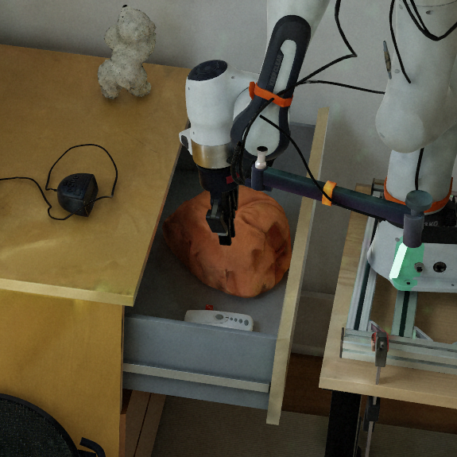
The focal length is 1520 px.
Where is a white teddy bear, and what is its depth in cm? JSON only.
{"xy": [138, 36], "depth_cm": 303.1}
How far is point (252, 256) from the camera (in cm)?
294.5
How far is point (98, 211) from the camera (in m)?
2.804
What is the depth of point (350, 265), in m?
2.831
